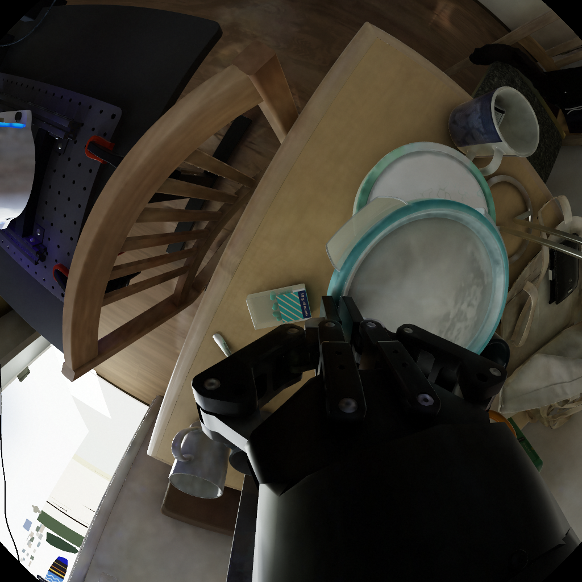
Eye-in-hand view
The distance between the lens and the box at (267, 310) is 31.7 centimetres.
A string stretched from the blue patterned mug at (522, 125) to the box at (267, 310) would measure 38.7 centimetres.
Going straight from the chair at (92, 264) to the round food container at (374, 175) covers 29.9 centimetres.
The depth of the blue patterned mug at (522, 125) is 17.5 centimetres.
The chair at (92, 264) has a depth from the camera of 23.2 centimetres.
